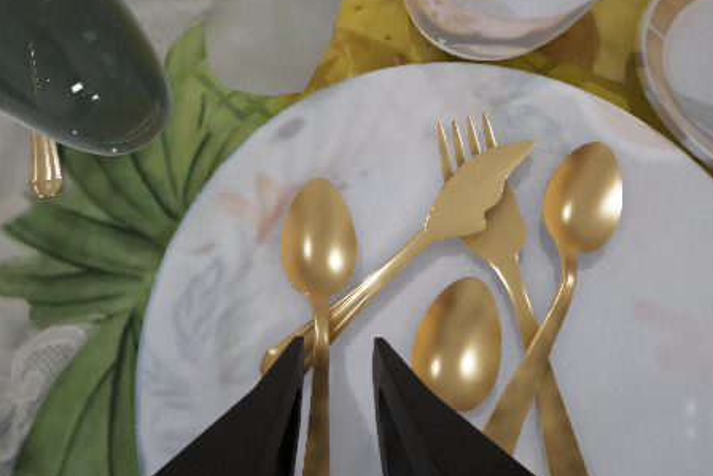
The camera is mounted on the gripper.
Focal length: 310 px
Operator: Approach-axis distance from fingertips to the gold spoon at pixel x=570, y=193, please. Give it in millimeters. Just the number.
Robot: 63
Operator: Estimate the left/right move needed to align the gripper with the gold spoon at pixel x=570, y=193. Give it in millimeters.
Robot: right by 110
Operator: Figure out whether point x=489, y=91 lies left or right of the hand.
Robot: right
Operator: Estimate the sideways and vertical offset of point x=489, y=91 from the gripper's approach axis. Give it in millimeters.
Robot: right by 74, up by 81
